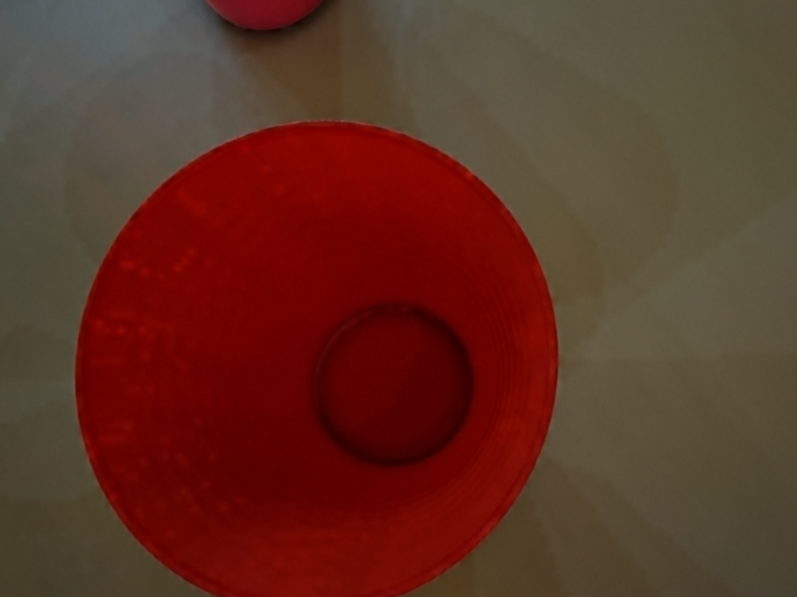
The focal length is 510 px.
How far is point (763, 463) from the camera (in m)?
0.150
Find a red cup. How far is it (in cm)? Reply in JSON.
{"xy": [329, 359], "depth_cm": 16.4}
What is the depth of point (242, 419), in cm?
12.2
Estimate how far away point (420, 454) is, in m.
0.157
